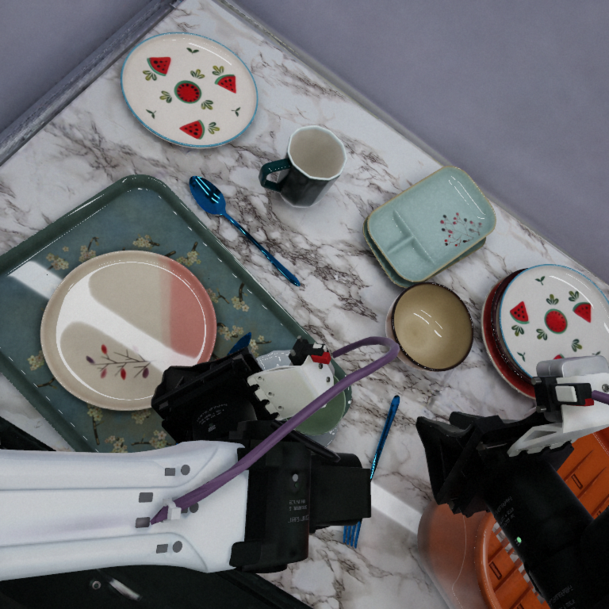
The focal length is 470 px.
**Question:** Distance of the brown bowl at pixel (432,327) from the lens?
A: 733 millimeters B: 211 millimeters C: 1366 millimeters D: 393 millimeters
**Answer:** A

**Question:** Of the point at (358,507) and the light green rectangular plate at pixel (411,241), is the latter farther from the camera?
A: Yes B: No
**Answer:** A

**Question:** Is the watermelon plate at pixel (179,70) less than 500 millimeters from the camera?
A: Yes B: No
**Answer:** B

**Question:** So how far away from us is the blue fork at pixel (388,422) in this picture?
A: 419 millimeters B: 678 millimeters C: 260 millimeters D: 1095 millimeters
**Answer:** B

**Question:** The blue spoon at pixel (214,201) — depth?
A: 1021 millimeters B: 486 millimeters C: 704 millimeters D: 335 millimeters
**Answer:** C

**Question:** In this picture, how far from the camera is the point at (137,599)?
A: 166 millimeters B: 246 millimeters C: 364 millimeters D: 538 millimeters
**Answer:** D

